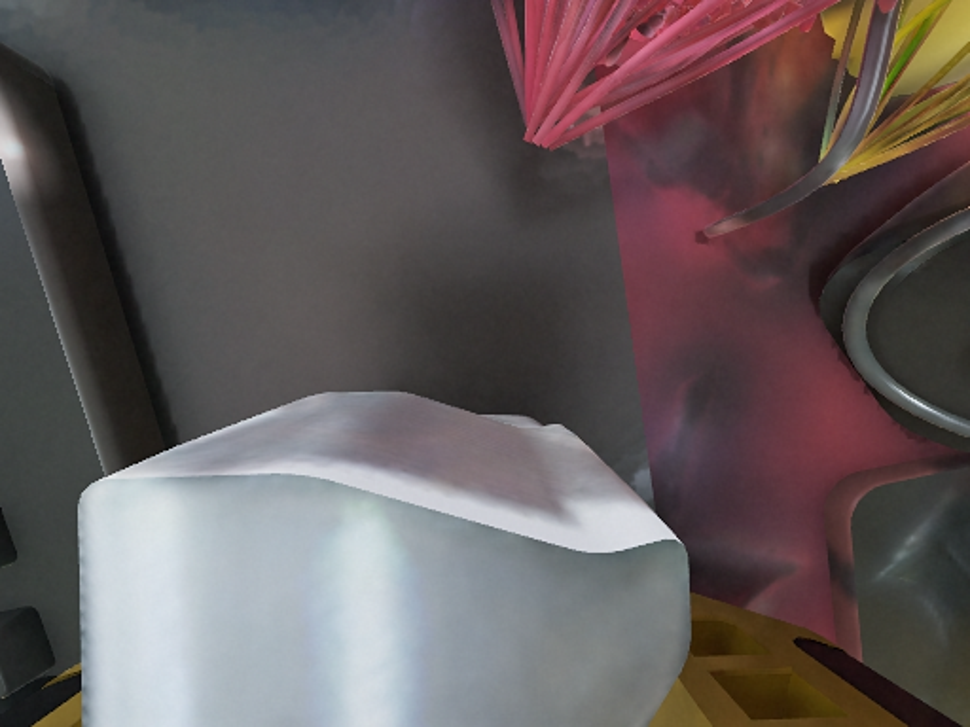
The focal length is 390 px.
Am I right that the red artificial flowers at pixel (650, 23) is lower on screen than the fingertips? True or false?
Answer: False
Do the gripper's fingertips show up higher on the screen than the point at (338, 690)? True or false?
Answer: True
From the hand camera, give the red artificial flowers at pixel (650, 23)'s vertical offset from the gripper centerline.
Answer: Up: 106 millimeters
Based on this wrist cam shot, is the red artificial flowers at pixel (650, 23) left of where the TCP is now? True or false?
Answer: False
